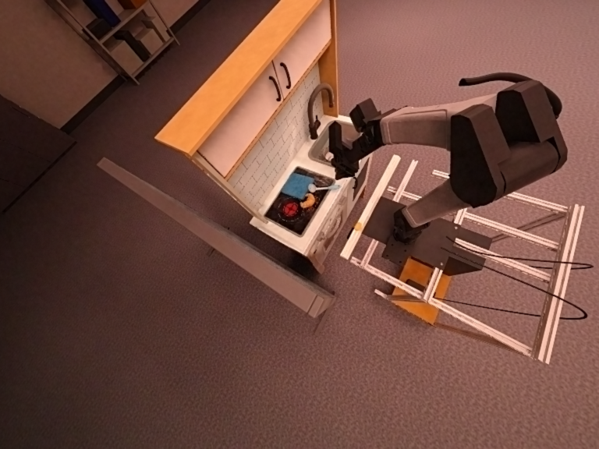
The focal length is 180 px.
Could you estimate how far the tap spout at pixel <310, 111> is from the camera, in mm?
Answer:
~726mm
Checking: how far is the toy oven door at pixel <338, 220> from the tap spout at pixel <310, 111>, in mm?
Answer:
~467mm
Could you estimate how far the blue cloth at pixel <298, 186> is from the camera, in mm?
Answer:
~755mm
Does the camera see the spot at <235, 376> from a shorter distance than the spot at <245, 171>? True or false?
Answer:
false
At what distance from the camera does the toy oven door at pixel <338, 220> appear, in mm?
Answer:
~832mm
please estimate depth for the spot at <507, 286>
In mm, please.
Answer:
~1001mm
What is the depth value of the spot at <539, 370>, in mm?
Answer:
~863mm
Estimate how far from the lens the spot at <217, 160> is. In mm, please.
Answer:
~438mm
